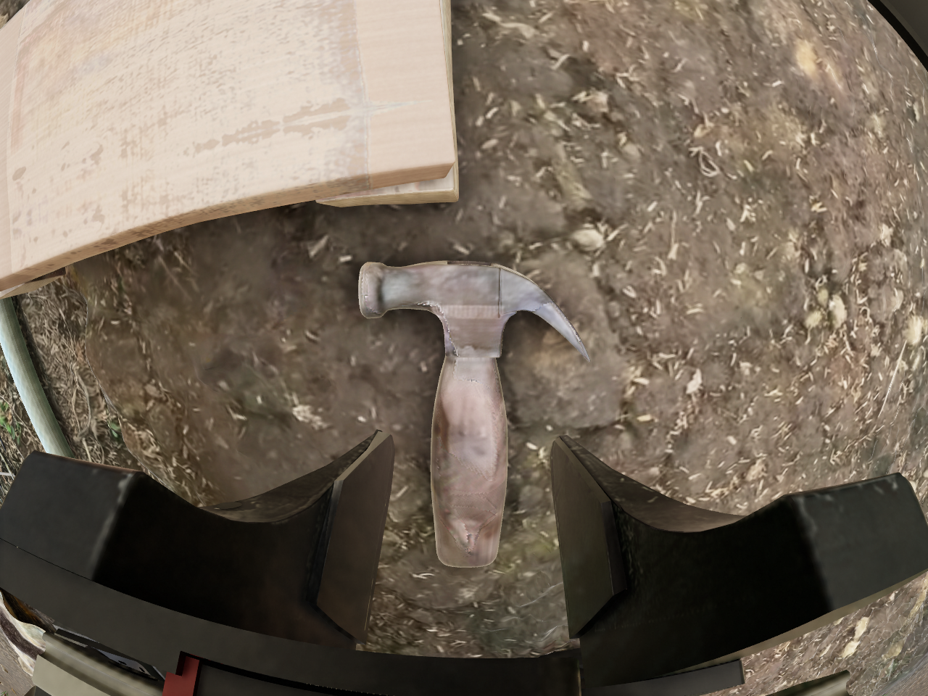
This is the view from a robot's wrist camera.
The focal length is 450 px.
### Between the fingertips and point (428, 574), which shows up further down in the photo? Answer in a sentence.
Point (428, 574) is further down in the photo.

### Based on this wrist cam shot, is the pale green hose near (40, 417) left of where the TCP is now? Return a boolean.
True

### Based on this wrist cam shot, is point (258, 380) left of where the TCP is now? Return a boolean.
True

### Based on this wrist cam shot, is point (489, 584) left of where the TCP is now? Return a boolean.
False

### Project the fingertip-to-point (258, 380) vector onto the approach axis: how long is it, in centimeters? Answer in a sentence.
For the fingertips to be even with point (258, 380), the arm must advance 7.1 centimeters.

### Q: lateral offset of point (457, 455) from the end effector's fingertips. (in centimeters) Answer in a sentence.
Compared with the fingertips, point (457, 455) sits off to the side by 0.6 centimeters to the left.

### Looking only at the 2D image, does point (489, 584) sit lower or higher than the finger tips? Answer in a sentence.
In the 2D image, point (489, 584) appears lower than the finger tips.

